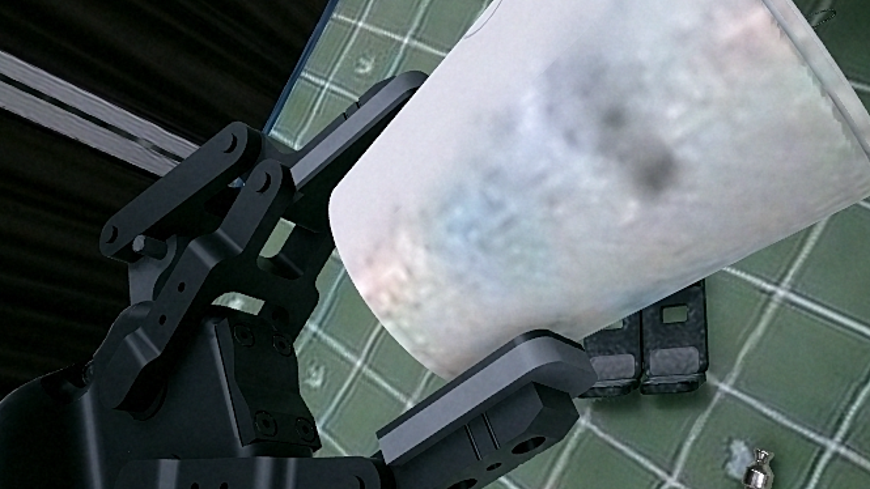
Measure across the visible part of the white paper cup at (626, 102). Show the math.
Real size ≈ 8.3 cm
Edge pixels: (332, 232), (808, 23)
Size in the image = √((808 − 332)² + (232 − 23)²) = 520 px
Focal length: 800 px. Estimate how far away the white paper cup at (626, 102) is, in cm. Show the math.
Distance from the camera = focal length × real size ÷ size in the image = 800 × 8.3 ÷ 520 = 12.8 cm
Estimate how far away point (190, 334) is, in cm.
18.4
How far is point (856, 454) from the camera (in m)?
0.319
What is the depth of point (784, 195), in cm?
12.0
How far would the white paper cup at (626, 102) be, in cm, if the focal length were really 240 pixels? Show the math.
Distance from the camera = focal length × real size ÷ size in the image = 240 × 8.3 ÷ 520 = 3.8 cm
